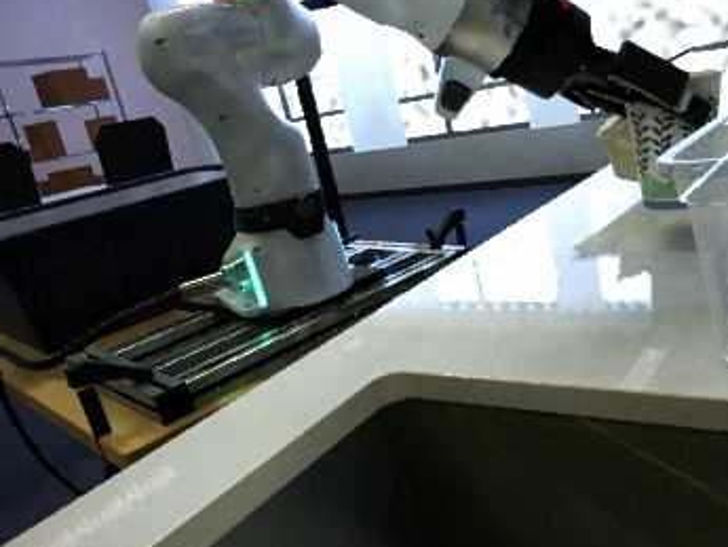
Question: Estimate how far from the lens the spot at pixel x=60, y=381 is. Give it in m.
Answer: By my estimate, the spot at pixel x=60, y=381 is 1.036 m from the camera.

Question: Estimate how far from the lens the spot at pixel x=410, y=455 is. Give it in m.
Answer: By my estimate, the spot at pixel x=410, y=455 is 0.466 m from the camera.

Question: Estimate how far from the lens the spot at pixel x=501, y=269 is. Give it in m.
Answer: By my estimate, the spot at pixel x=501, y=269 is 0.608 m from the camera.

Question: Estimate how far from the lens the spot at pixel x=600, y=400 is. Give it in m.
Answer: By my estimate, the spot at pixel x=600, y=400 is 0.358 m from the camera.

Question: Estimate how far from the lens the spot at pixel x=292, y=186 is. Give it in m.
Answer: By my estimate, the spot at pixel x=292, y=186 is 0.918 m from the camera.

